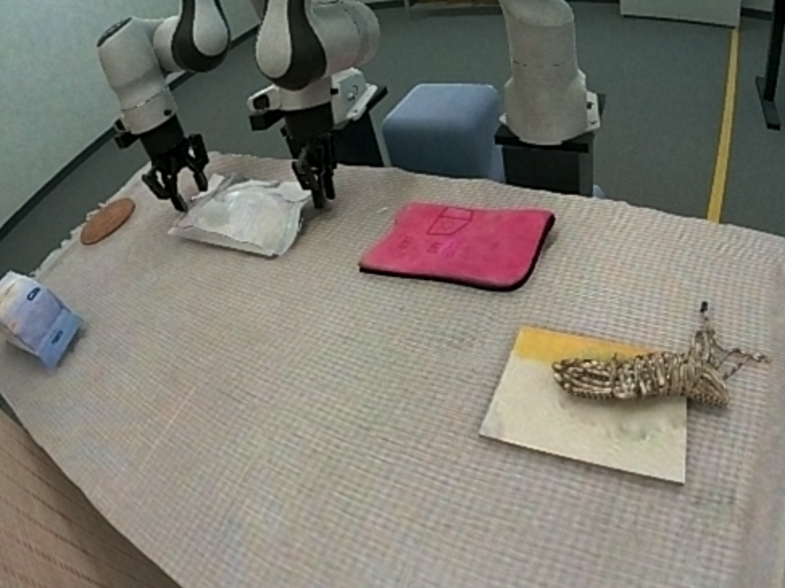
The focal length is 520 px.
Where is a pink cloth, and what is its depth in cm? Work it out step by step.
Pixel: (418, 232)
Edge pixels: (377, 241), (539, 252)
Span in pixels = √((539 − 377)² + (252 − 241)²) = 162 px
Physical span ≈ 23.3 cm
Depth = focal length × physical span ÷ span in pixels = 520 × 23.3 ÷ 162 = 74.8 cm
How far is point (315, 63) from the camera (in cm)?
55.5
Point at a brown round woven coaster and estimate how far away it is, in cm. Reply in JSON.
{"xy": [121, 210], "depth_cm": 101.4}
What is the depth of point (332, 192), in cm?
83.7
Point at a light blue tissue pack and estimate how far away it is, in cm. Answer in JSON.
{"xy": [49, 324], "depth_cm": 70.1}
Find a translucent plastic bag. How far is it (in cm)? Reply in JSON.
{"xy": [271, 248], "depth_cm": 78.2}
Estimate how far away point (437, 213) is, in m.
0.77
